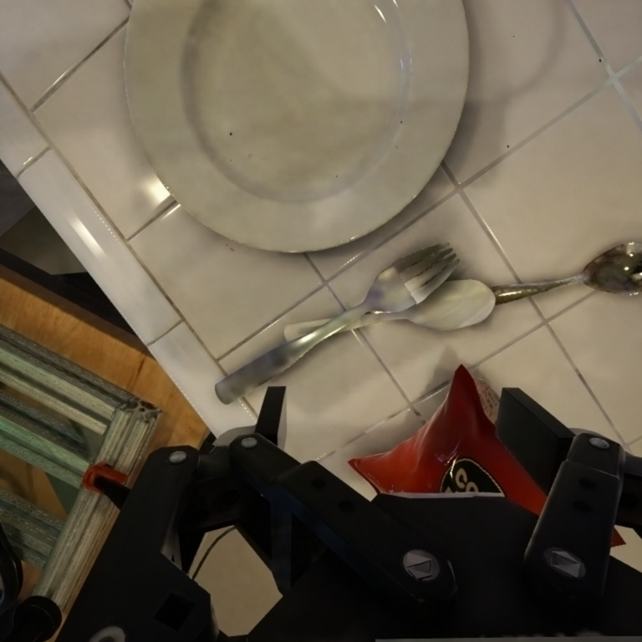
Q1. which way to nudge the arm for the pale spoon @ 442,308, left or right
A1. Right.

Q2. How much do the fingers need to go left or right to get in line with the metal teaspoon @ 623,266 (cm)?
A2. Right: 17.4 cm.

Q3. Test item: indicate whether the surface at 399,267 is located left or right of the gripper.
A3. Right.

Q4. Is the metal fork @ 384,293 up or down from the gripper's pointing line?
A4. Up.

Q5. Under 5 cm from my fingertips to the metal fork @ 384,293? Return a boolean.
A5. False

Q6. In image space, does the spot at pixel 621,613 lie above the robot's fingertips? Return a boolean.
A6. False.

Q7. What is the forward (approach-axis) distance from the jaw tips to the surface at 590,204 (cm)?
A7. 11.4 cm.

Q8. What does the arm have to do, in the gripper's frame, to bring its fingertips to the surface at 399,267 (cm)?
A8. Right: 2.8 cm, then up: 3.7 cm, then forward: 11.9 cm.

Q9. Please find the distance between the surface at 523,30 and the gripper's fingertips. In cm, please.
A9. 24.6 cm.

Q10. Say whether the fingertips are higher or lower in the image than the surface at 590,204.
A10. Lower.

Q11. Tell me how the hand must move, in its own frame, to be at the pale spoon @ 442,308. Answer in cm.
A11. Right: 5.8 cm, then up: 1.0 cm, then forward: 11.2 cm.

